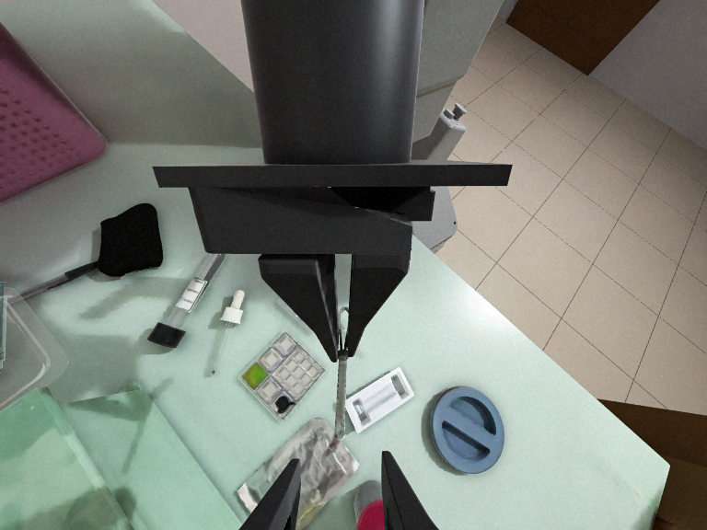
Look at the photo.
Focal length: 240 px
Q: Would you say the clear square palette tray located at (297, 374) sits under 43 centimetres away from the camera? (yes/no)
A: Yes
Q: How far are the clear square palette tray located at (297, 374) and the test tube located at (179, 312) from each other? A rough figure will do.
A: 16 centimetres
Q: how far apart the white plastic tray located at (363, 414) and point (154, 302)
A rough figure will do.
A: 30 centimetres
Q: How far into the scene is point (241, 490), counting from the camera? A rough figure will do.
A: 25 centimetres
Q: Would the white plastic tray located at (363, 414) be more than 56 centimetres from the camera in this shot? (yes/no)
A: No
